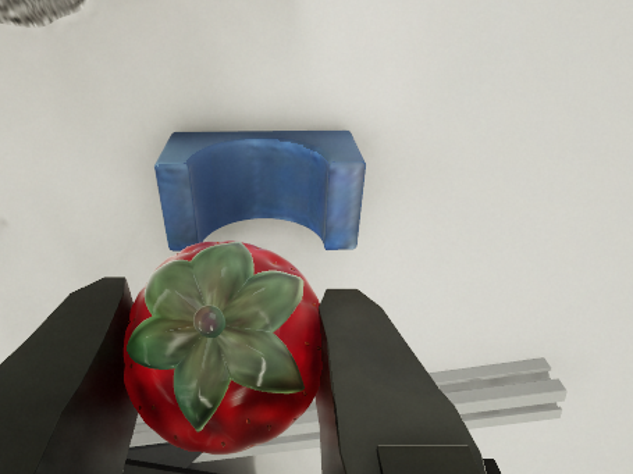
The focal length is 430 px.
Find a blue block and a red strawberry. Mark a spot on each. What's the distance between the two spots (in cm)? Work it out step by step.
Blue block: at (202, 196), depth ≈ 13.4 cm
Red strawberry: at (206, 380), depth ≈ 6.9 cm
Offset in the image plane ≈ 3.9 cm
Depth offset = 13.4 − 6.9 = 6.5 cm
Total distance = √(offset in the image plane² + depth offset²) = √(3.9² + 6.5²) = 7.6 cm
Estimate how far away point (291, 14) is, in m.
0.126
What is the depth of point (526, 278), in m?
0.180
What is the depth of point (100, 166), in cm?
15.1
